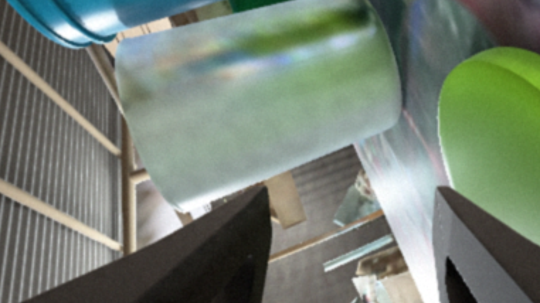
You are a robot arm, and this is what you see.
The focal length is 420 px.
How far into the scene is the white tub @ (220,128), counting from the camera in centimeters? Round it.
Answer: 28
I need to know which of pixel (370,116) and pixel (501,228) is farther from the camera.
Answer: pixel (370,116)
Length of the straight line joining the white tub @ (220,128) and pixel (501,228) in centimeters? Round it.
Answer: 23
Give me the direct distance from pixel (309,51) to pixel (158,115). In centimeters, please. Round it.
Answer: 10
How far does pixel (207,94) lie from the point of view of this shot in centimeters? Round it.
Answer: 27
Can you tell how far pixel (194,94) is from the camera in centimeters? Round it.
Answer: 27
